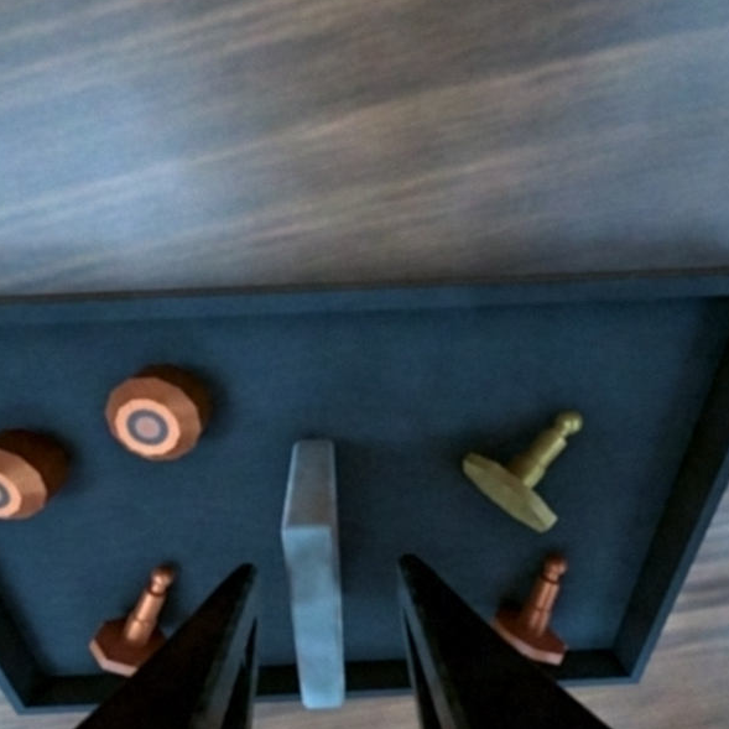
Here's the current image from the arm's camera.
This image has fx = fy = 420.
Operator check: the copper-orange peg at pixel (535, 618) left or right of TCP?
right

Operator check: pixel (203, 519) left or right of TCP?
left

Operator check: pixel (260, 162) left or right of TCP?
left

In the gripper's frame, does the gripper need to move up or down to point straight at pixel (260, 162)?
up

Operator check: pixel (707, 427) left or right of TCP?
right

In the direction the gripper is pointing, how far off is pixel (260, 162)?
2.6 centimetres

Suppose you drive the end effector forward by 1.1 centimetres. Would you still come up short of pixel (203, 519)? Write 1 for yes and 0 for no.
1

